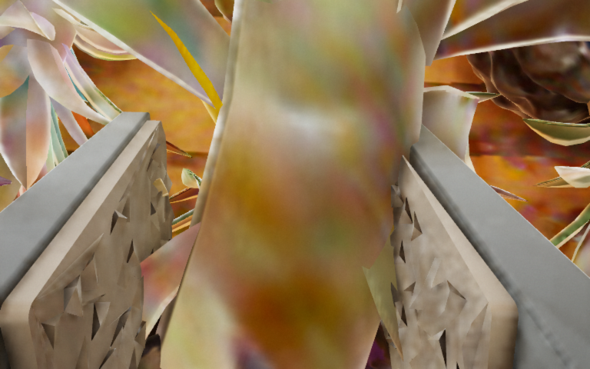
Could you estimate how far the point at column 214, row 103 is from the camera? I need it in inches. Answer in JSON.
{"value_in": 2.7}
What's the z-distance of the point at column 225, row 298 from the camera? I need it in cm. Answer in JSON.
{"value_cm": 6.0}
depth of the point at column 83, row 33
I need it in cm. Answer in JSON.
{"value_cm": 16.2}
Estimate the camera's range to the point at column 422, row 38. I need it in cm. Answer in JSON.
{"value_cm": 6.4}
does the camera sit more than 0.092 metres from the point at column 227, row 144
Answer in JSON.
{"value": false}
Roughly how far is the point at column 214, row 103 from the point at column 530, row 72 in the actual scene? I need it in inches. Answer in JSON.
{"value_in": 4.9}
